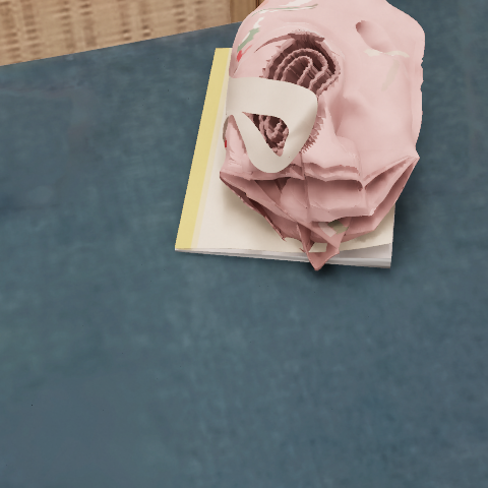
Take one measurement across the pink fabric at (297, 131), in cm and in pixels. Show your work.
True size ≈ 13.0 cm
Endpoints: (222, 128), (417, 138)
Size in the image = √((417 - 222)² + (138 - 128)²) = 195 px
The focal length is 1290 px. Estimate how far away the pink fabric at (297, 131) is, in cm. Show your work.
Depth = focal length × true size / size in the image = 1290 × 13.0 / 195 = 86.0 cm
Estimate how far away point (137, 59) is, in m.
1.010
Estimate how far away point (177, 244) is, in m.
0.880
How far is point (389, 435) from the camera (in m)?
0.776
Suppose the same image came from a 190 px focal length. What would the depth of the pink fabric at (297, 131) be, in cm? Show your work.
Depth = focal length × true size / size in the image = 190 × 13.0 / 195 = 12.7 cm
